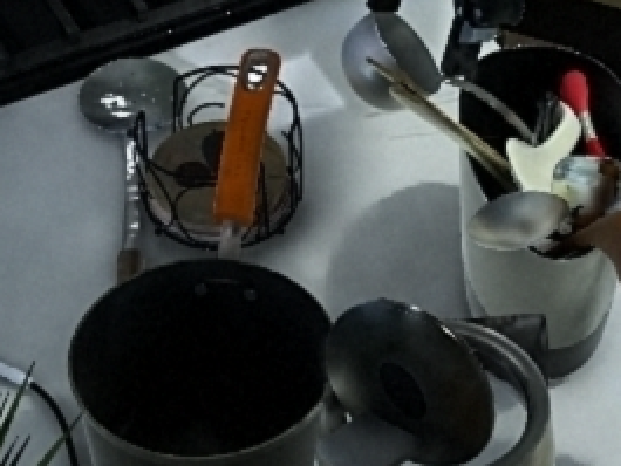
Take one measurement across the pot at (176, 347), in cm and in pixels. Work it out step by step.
Real size ≈ 14.9 cm
Edge pixels: (75, 332), (302, 288)
Size in pixels = √((302 − 75)² + (332 − 288)²) = 231 px
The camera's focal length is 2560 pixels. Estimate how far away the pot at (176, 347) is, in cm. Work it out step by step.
Distance = focal length × real size / size in pixels = 2560 × 14.9 / 231 = 165.1 cm
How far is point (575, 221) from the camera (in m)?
1.634
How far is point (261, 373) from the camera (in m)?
1.724
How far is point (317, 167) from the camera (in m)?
1.897
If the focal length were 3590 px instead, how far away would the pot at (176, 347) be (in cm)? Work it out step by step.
Distance = focal length × real size / size in pixels = 3590 × 14.9 / 231 = 231.6 cm
